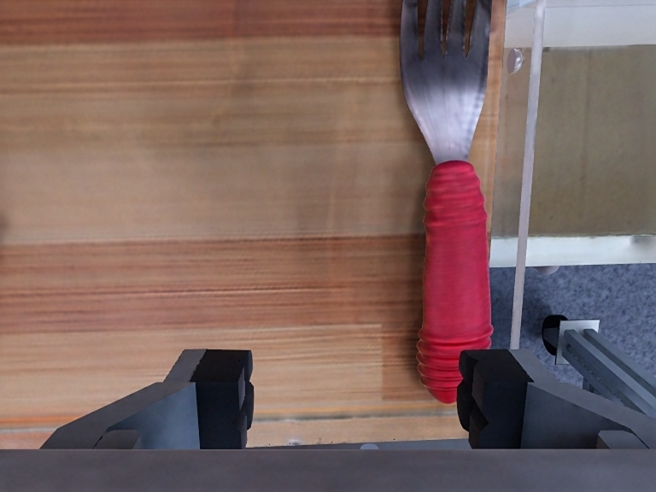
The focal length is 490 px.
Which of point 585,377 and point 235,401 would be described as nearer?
point 235,401

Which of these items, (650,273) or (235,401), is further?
(650,273)

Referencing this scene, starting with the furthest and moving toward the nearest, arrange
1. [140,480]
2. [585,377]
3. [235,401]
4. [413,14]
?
[585,377]
[413,14]
[235,401]
[140,480]

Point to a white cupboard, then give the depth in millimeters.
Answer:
[571,254], 238 millimeters

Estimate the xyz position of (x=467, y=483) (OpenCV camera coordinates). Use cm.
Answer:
(1.5, 2.6, 5.3)

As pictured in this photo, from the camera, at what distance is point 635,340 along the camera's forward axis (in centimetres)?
72.8

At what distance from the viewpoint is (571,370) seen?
0.739 meters

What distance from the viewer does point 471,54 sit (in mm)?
140

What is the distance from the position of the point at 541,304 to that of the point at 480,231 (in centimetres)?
63.5

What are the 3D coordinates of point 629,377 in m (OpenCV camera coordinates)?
(0.319, 0.139, 0.517)

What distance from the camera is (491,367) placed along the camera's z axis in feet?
0.325

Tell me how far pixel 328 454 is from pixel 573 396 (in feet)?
0.170

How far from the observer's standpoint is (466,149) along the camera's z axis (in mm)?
142

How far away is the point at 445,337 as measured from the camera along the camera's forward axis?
0.147 meters

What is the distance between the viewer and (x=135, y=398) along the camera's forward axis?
0.284 feet

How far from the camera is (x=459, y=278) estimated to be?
14.3cm

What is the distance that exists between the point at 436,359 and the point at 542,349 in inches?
25.88

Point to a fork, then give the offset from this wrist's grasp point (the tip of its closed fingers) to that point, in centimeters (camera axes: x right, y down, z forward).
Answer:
[453,329], offset (3.1, -0.5, 3.3)

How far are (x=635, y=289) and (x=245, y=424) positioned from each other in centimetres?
76.2
